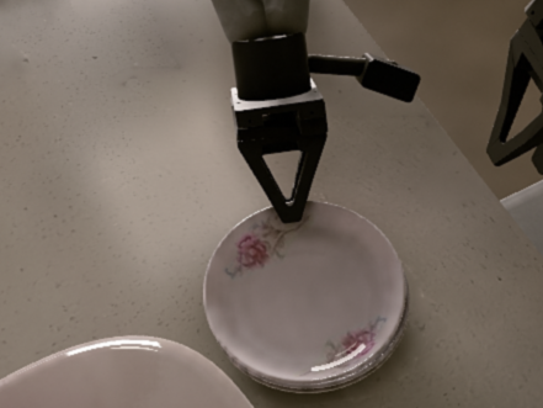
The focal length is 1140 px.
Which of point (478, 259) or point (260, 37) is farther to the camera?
point (478, 259)

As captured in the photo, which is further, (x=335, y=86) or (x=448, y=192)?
(x=335, y=86)

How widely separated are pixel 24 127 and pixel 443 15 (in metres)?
1.36

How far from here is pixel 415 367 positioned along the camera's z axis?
0.86 metres

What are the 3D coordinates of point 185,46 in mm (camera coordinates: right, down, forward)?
(-83, -151, 1087)

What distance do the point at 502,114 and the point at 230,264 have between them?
27.8 cm

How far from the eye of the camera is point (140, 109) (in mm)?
1042

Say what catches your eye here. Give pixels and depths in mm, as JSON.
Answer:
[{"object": "white flower plate", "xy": [308, 301], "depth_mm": 872}]

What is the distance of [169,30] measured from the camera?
3.616ft

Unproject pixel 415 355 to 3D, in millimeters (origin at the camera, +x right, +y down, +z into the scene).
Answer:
(109, 115, 863)

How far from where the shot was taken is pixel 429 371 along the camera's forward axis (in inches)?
33.62

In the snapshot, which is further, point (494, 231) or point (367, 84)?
point (494, 231)

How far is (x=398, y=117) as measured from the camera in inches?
39.70

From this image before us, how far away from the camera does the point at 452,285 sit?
898mm

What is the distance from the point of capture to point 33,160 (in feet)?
3.33

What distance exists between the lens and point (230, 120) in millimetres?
1024

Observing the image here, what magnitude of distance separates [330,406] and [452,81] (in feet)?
4.52

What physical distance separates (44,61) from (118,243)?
0.782 feet
